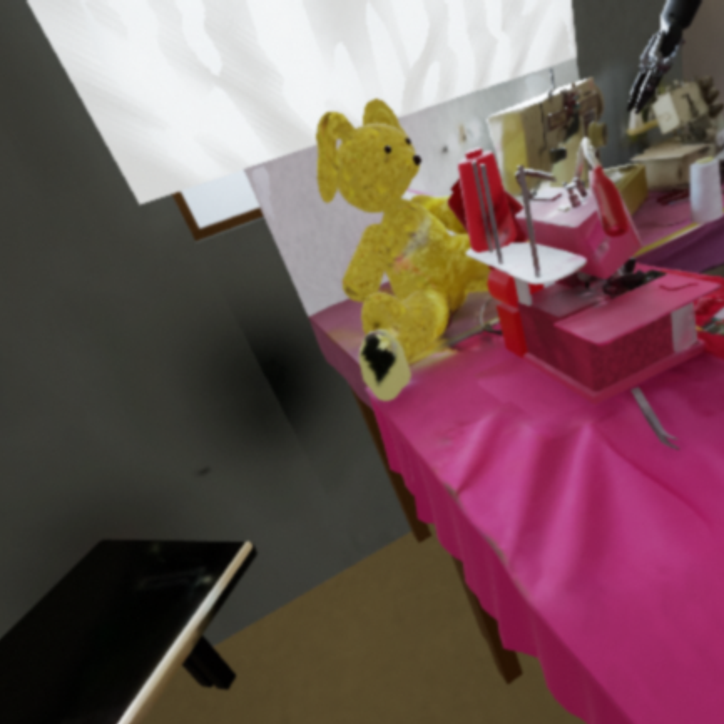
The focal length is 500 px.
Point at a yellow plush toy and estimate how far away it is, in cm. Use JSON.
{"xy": [378, 179], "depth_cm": 78.5}
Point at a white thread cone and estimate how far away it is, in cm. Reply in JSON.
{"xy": [709, 203], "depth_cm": 93.2}
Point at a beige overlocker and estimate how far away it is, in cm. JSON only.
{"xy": [667, 159], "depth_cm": 116.4}
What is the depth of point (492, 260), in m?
0.60
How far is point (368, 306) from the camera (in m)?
0.72
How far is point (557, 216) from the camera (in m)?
0.55
